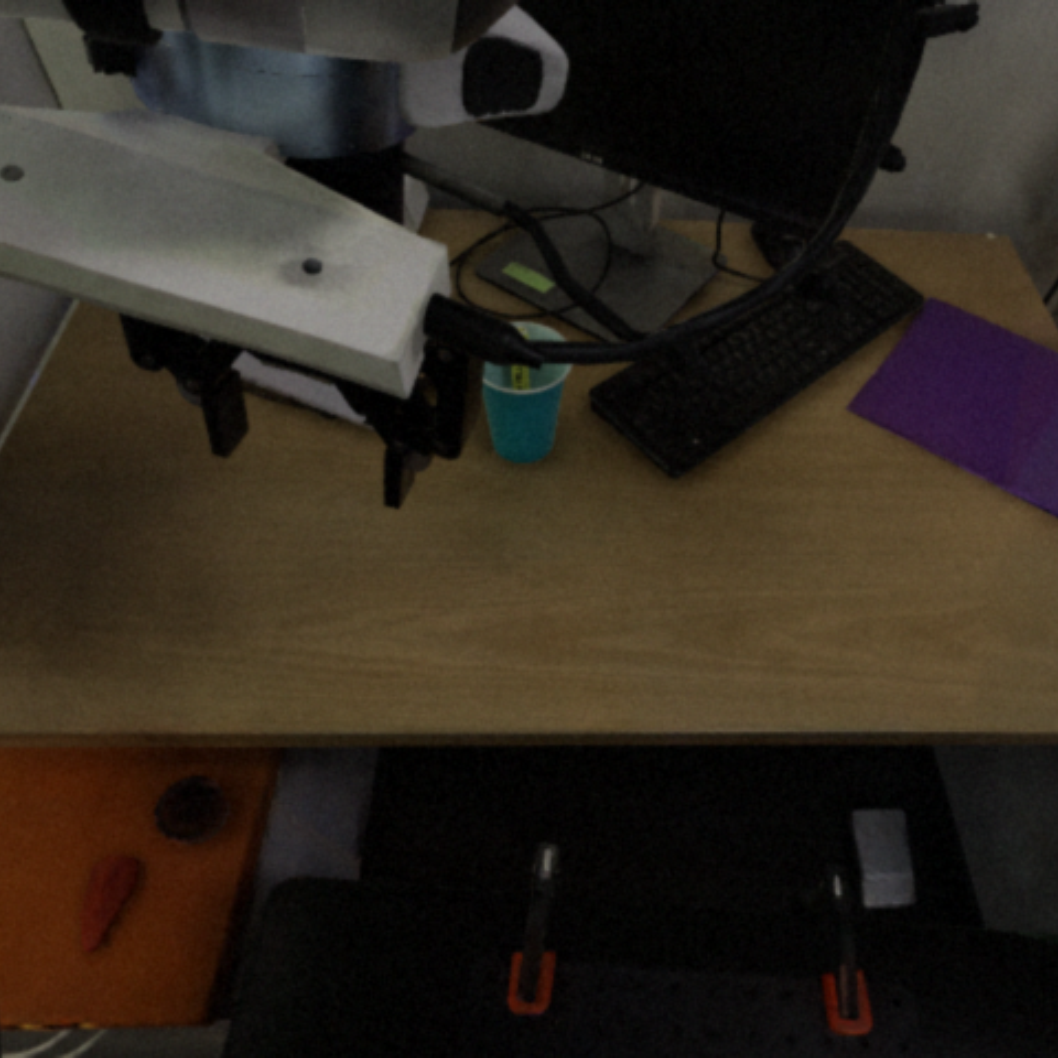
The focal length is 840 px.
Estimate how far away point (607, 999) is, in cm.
56.3
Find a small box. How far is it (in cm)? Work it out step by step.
Pixel: (887, 836)
Edges: (875, 809), (888, 908)
Size in pixels = sqrt((888 - 875)^2 + (908 - 809)^2) = 100 px
True size: about 15.1 cm
Depth = focal length * true size / size in pixels = 840 * 15.1 / 100 = 126.8 cm
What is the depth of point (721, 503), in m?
0.85
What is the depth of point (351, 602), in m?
0.75
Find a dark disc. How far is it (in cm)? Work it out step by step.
Pixel: (190, 816)
Edges: (168, 787), (215, 834)
Size in pixels = sqrt((215 - 168)^2 + (834 - 787)^2) = 66 px
True size: about 6.7 cm
Depth = focal length * true size / size in pixels = 840 * 6.7 / 66 = 85.3 cm
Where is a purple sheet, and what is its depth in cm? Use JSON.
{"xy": [929, 397], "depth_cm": 95.1}
